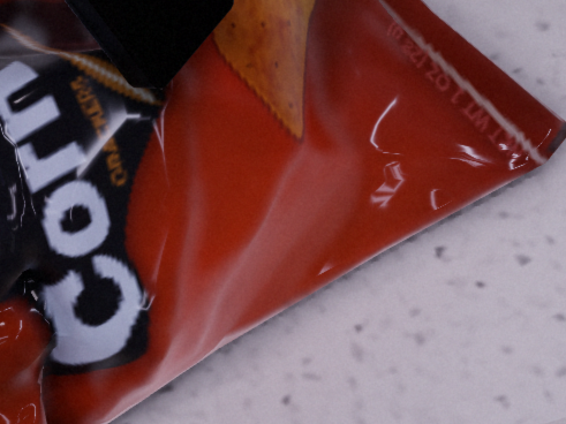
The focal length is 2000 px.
In the real scene, the surface at <9, 67> and the surface at <1, 46> are separated by 0.02 m, point to point.
Seen from the camera, the surface at <182, 2> lies at a depth of 0.31 m.
In camera coordinates, the surface at <520, 320> has a depth of 0.38 m.
